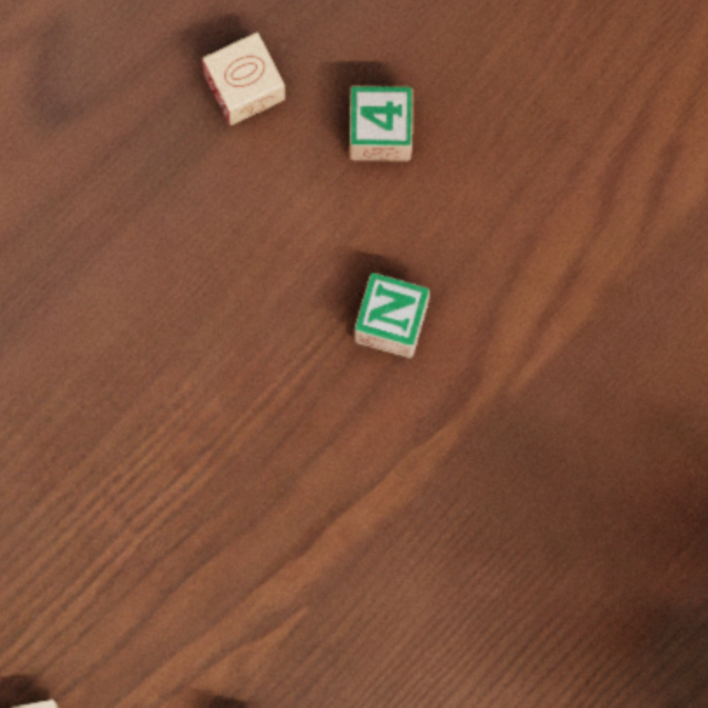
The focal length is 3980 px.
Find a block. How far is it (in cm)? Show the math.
Pixel: (395, 307)
Opposite edges: (381, 349), (401, 280)
Apparent span = sqrt((401 - 381)^2 + (349 - 280)^2) = 72 px
Physical span ≈ 3.5 cm
Depth = focal length * physical span / apparent span = 3980 * 3.5 / 72 = 193.5 cm
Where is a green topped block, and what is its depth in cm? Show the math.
Pixel: (373, 131)
Opposite edges: (380, 87), (380, 160)
Apparent span = 160 - 87 = 73 px
Physical span ≈ 3.7 cm
Depth = focal length * physical span / apparent span = 3980 * 3.7 / 73 = 201.7 cm
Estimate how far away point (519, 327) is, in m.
1.907
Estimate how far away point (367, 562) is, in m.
1.880
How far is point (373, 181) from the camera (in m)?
1.921
